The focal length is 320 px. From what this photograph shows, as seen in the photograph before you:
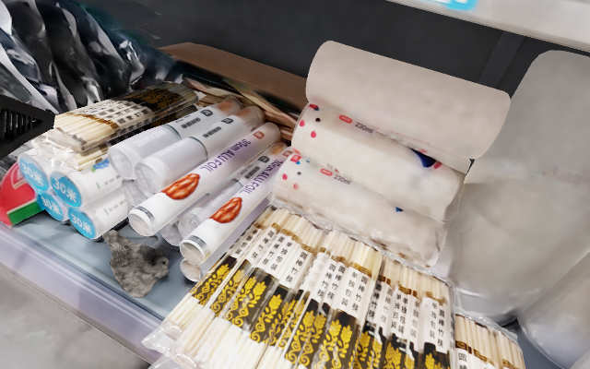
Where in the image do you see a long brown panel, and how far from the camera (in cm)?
[251,68], 59.6 cm

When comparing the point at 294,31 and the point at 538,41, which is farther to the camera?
the point at 294,31

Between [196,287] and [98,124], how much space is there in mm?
241

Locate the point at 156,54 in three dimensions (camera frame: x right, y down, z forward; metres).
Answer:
(-0.238, -0.223, 0.556)

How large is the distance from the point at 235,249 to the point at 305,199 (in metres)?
0.113

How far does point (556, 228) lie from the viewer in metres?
0.350

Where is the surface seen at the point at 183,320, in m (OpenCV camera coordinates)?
(-0.109, 0.134, 0.319)

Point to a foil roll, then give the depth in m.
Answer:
(217, 232), 0.374 m

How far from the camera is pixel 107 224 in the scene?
17.56 inches

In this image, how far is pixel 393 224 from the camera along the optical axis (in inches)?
16.13

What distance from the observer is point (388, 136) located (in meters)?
0.399

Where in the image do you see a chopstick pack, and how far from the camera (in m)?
(67, 133), 0.378 m

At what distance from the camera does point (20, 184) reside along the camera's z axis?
0.436 metres

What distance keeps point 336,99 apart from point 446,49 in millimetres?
263

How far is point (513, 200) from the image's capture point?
36.4cm

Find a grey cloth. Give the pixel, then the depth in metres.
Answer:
(136, 260), 0.428 metres

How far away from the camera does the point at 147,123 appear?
46.6 centimetres

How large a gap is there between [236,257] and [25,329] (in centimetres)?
39.1

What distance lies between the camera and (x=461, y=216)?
423mm

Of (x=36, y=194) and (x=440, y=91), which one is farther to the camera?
(x=36, y=194)
